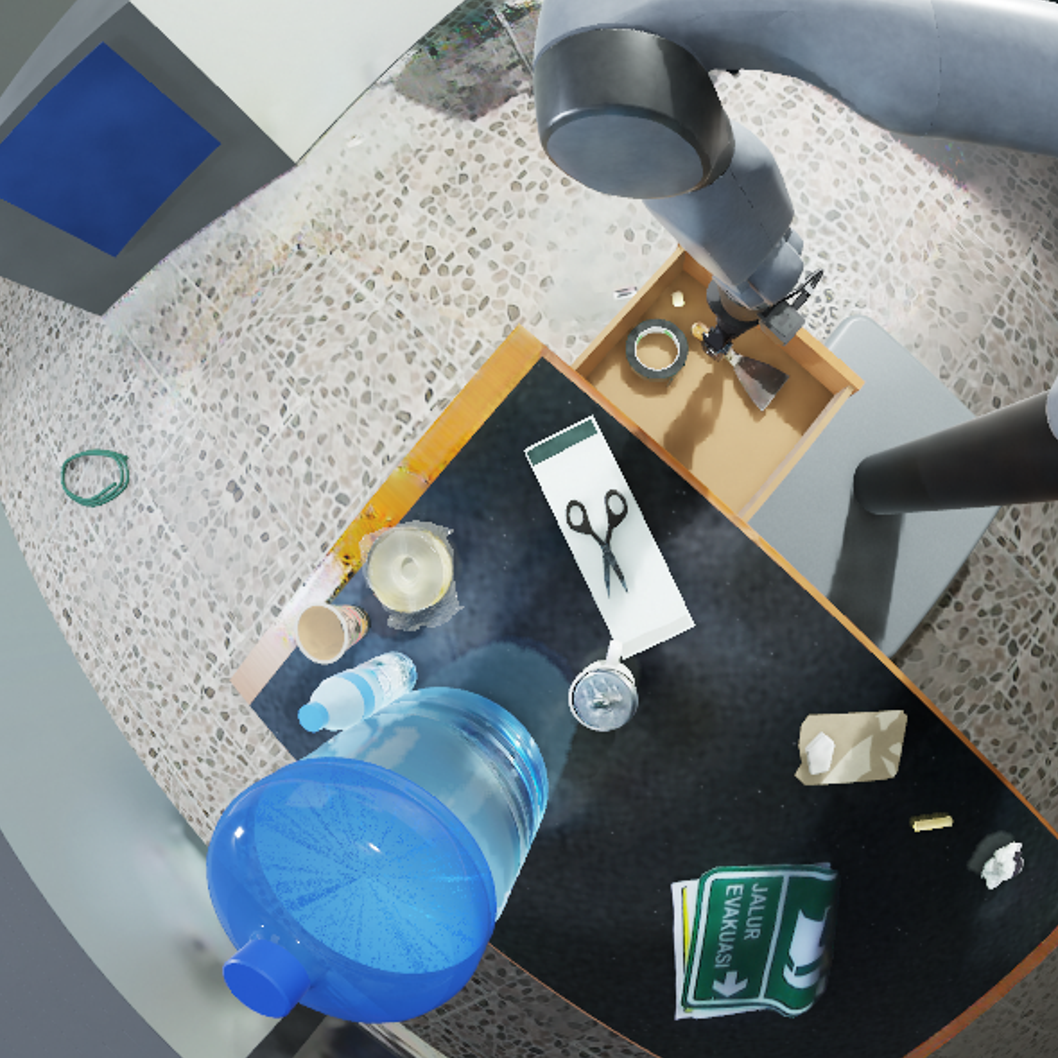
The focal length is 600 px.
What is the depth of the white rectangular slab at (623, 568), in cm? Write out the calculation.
Actual span ≈ 29.7 cm
Endpoints: (558, 432), (659, 643)
Span in the image = √((659 − 558)² + (643 − 432)²) = 234 px
Distance from the camera = focal length × actual span ÷ span in the image = 600 × 29.7 ÷ 234 = 76.2 cm
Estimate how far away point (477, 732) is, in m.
0.61
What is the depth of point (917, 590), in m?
1.09
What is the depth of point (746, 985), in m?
0.61
